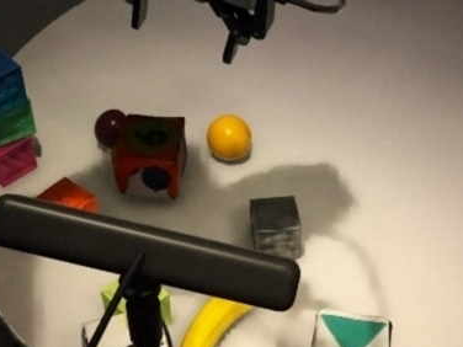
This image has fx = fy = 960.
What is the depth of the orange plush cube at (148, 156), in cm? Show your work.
Real size ~ 10.4 cm
Edge pixels: (146, 197), (151, 115)
Size in pixels = sqrt((151 - 146)**2 + (197 - 115)**2) = 82 px
Distance from the camera = focal length * real size / size in pixels = 960 * 10.4 / 82 = 121.8 cm
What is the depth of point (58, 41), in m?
1.447
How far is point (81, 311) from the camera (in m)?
1.092
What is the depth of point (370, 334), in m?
0.985
